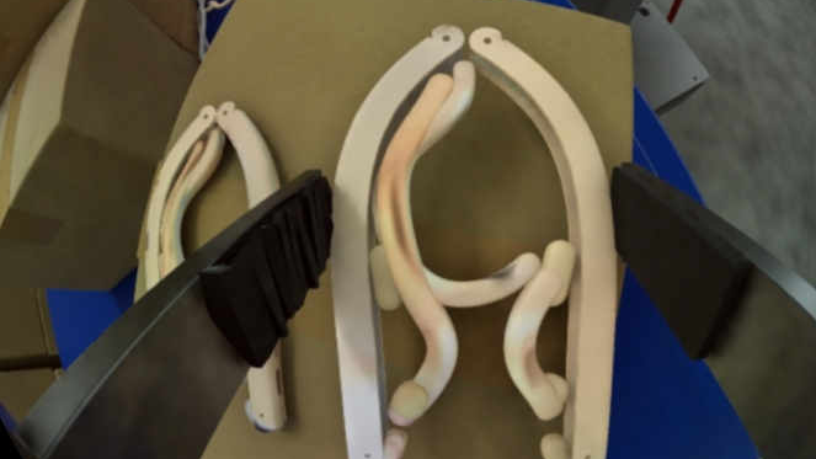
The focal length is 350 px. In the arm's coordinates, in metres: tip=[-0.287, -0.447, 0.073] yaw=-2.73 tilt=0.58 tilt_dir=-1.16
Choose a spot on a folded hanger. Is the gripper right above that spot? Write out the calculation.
Folded hanger: pixel (250, 147)
Spot straight below the gripper: (471, 220)
Error right in the picture ~ -0.081 m
Error up in the picture ~ 0.027 m
Picture right, in the arm's axes = (cos(yaw), sin(yaw)) = (cos(-2.73), sin(-2.73)) = (-0.916, -0.400)
Picture up, in the arm's axes = (-sin(yaw), cos(yaw)) = (0.400, -0.916)
Move = error right * picture right + error up * picture up = -0.081 * (-0.916, -0.400) + 0.027 * (0.400, -0.916) = (0.085, 0.008) m
Target = tip + move = (-0.287, -0.447) + (0.085, 0.008) = (-0.202, -0.439) m
Length of the move = sqrt(0.085**2 + 0.008**2) = 0.085 m
Lined up (within 0.02 m)? 0.085 >= 0.02, so no
